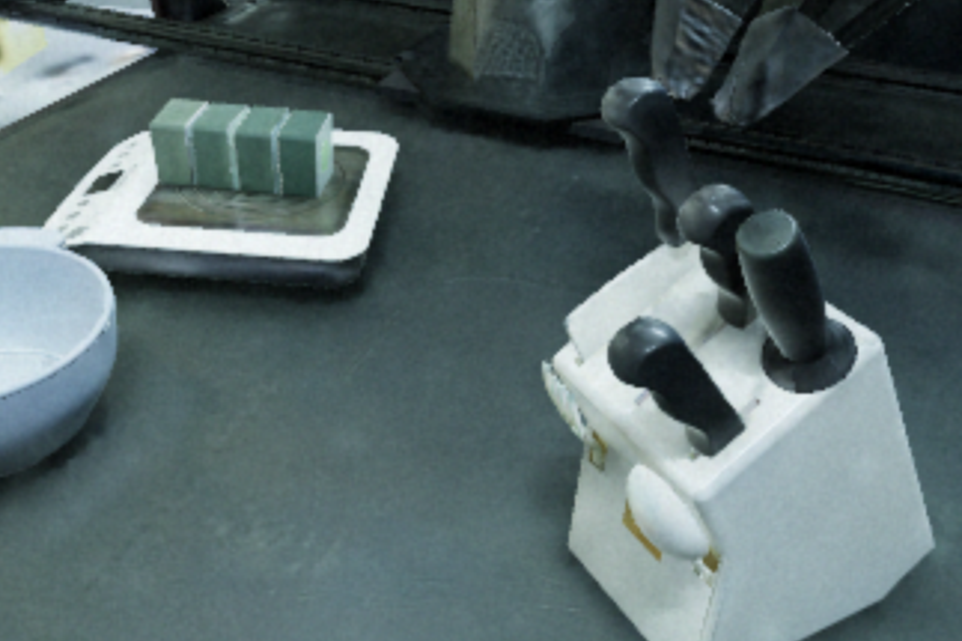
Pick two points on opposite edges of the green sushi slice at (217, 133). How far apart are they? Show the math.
Physical size ≈ 4.6 cm
Edge pixels: (210, 187), (222, 104)
Size in the image = √((222 − 210)² + (187 − 104)²) = 84 px
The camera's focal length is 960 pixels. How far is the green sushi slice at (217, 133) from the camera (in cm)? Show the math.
Distance from the camera = focal length × physical size / size in the image = 960 × 4.6 / 84 = 52.6 cm
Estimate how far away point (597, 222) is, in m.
0.582
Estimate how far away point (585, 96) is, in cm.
67.6
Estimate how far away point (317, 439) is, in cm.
42.0
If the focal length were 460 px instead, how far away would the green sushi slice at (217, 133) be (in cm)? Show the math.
Distance from the camera = focal length × physical size / size in the image = 460 × 4.6 / 84 = 25.2 cm
